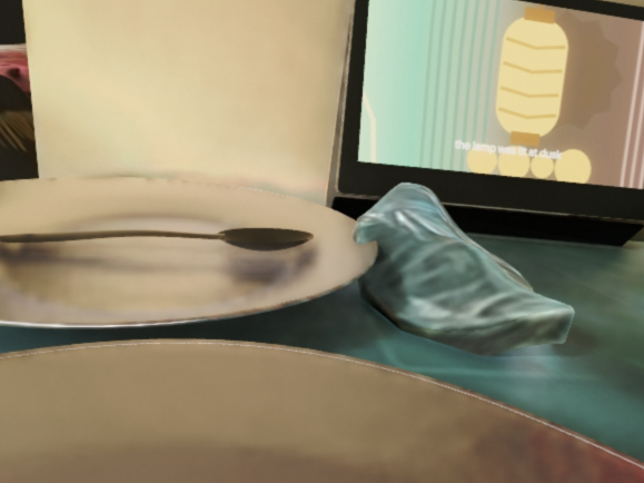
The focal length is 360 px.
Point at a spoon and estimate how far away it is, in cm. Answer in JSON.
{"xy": [239, 235], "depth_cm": 20.0}
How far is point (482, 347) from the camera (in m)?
0.126
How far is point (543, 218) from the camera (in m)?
0.302
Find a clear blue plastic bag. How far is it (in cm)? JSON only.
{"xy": [409, 288], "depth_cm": 15.2}
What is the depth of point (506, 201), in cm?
29.3
